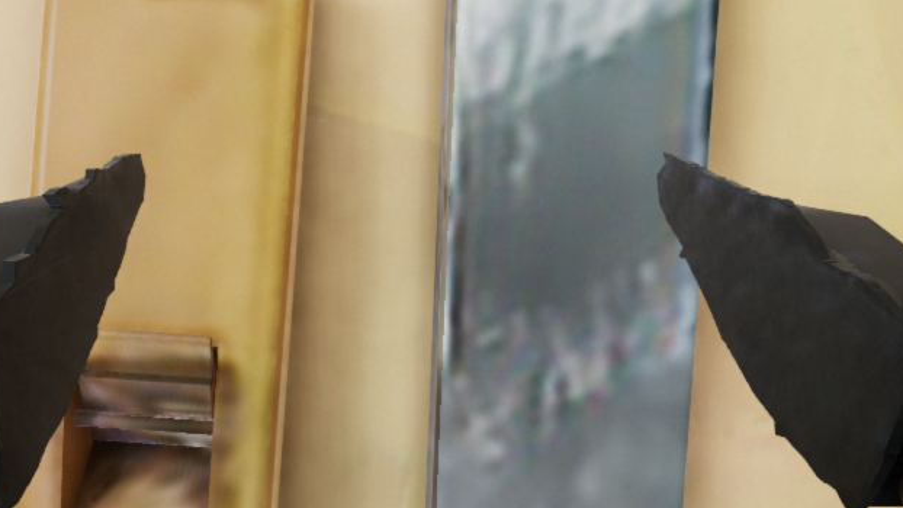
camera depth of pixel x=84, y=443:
18.3 cm
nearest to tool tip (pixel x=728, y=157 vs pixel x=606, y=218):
pixel x=606, y=218
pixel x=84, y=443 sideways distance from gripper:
left: 7.1 cm
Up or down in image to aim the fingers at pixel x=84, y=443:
down
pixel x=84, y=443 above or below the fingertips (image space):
below
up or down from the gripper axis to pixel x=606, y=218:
down
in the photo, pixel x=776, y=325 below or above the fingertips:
below
